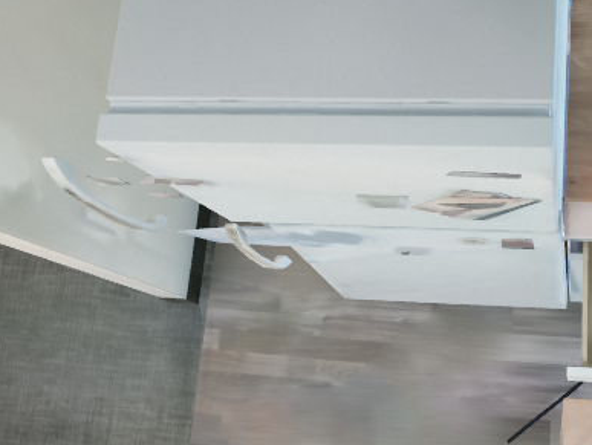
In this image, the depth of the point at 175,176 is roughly 155 cm.
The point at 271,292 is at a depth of 306 cm.
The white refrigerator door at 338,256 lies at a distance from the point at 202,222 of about 110 cm.
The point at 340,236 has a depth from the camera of 189 cm.
